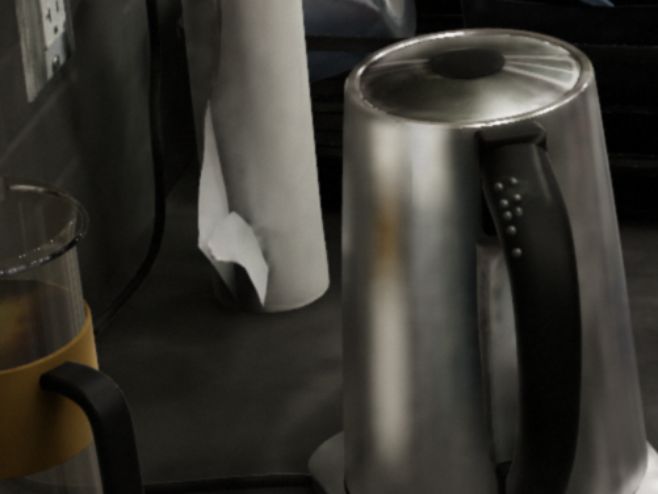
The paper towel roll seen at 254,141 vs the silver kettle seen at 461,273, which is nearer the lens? the silver kettle
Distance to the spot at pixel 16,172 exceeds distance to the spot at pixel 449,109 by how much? 0.25 m
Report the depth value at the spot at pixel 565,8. 1.67 m
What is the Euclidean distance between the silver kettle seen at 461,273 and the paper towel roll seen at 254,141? 0.31 m
